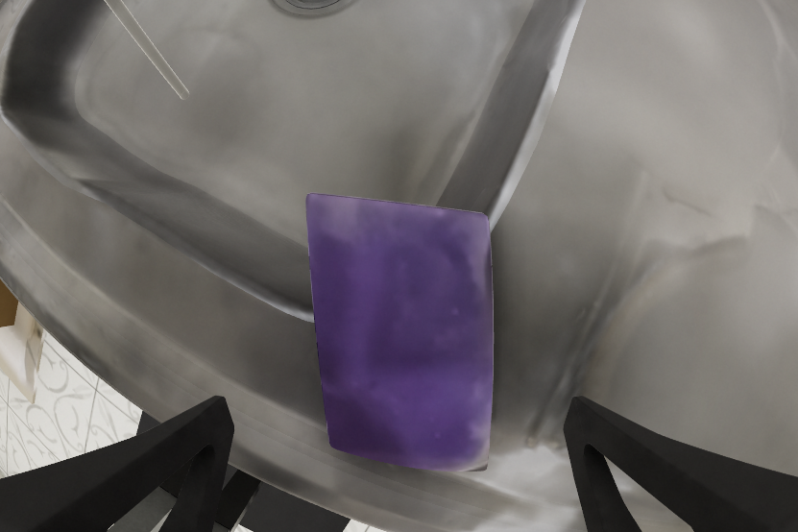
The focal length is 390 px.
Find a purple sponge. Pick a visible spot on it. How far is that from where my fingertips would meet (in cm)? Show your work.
Where the fingertips would meet: pixel (398, 423), depth ≈ 9.9 cm
Purple sponge: pixel (403, 352), depth ≈ 15.2 cm
Ahead = object depth - fingertip depth = 15.2 - 9.9 = 5.3 cm
Right of the fingertips ≈ 0.1 cm
Down from the fingertips ≈ -0.3 cm
Distance = sqrt(ahead^2 + right^2 + down^2) = sqrt(5.3^2 + 0.1^2 + (-0.3)^2) = 5.3 cm
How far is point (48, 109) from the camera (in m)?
0.234
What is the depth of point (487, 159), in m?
0.235
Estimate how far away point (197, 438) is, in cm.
7.7
